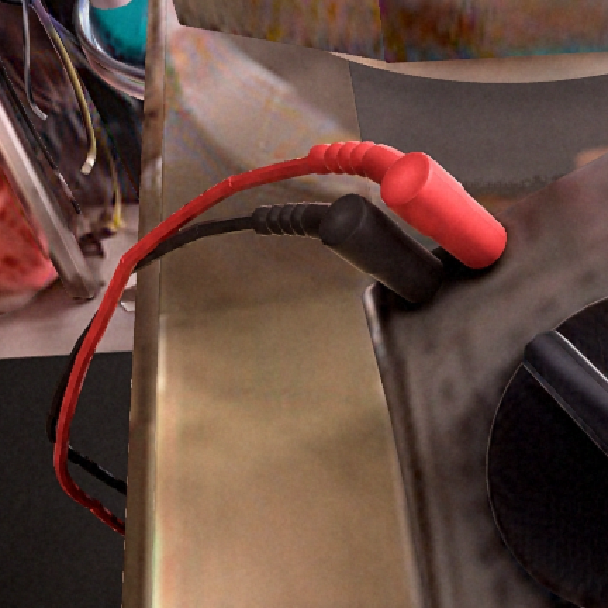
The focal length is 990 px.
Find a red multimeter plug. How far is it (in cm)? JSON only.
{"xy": [408, 189], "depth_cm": 15.4}
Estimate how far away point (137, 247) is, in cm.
20.7
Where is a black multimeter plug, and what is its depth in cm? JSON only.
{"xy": [361, 239], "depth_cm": 15.9}
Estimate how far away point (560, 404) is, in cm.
13.9
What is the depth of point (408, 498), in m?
0.16
